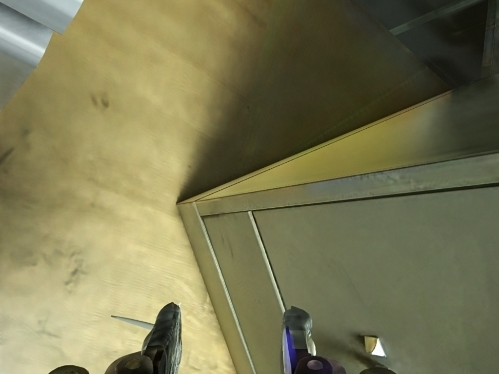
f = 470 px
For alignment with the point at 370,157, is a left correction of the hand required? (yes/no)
No.
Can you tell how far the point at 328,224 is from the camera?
33.7 cm.
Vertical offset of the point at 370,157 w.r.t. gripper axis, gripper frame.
Up 3.6 cm.
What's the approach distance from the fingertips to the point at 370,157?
17.6 cm.
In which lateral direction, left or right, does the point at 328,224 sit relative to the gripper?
Right.
